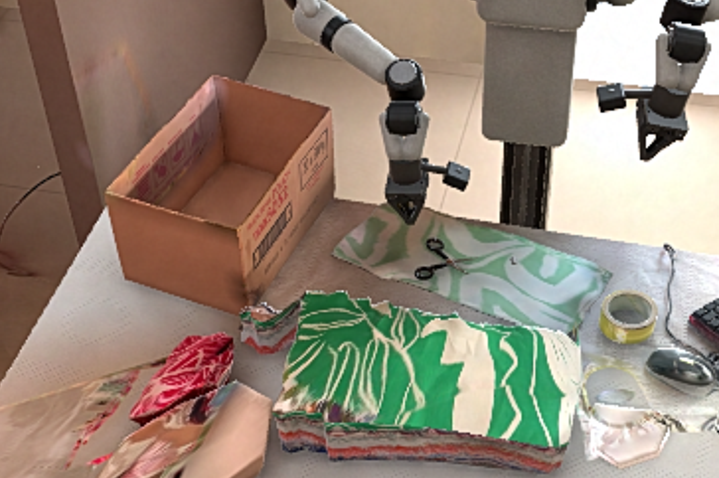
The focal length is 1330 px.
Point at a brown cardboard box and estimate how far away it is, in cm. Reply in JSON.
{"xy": [218, 218], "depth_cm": 263.8}
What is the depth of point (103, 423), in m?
2.274
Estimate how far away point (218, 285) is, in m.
2.421
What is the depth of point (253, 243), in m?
2.373
